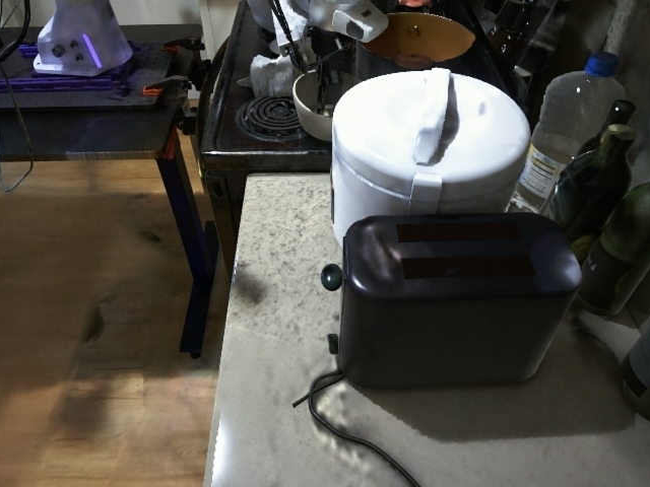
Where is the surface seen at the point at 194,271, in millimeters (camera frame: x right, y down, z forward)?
(-452, 97, 1744)

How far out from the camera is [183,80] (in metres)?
1.129

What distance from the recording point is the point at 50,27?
3.661 feet

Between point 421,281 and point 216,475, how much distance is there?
0.331m

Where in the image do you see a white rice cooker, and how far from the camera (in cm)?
(480, 147), 62.1 cm

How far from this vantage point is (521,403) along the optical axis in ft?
2.141

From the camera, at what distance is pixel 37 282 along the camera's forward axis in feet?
6.274

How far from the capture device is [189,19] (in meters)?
2.519

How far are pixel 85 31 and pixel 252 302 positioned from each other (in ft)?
2.516

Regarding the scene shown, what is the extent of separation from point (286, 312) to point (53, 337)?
1344 mm

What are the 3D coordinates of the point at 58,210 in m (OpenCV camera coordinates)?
(-1.165, -0.144, 2.195)

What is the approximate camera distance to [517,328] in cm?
58.1

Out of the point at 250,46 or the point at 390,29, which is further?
the point at 250,46

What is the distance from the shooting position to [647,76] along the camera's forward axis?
2.313 feet

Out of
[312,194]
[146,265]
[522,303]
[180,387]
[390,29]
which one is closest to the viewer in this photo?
[522,303]

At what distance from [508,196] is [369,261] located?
0.231 metres

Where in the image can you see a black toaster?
(448, 304)

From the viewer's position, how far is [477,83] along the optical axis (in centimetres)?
72.4

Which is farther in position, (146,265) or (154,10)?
(154,10)
